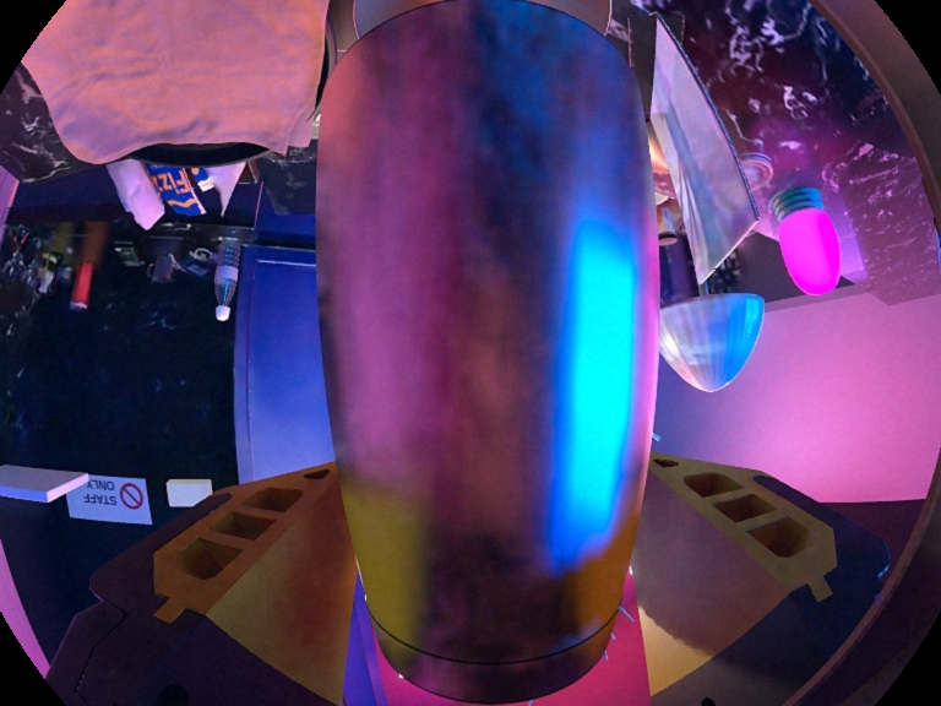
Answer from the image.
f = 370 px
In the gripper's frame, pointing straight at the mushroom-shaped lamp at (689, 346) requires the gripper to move down.
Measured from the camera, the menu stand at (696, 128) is 21 centimetres away.
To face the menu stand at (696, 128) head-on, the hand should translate 16 centimetres to the right and 13 centimetres up.
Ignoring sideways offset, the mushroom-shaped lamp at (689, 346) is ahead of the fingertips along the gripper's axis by 22 centimetres.
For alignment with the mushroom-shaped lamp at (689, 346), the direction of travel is right.
